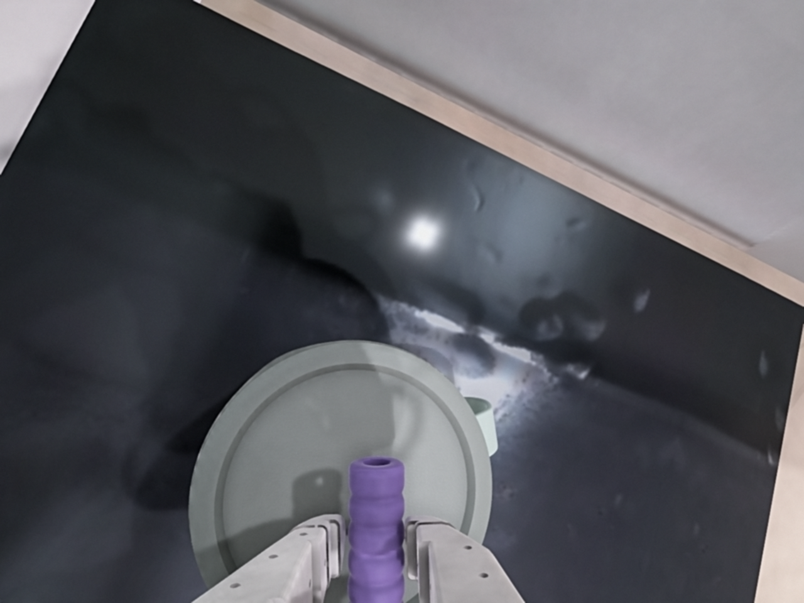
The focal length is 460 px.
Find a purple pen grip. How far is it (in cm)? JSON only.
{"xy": [380, 473], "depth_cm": 9.8}
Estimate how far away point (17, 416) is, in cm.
19.0
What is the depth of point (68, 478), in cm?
19.3
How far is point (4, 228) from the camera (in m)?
0.196
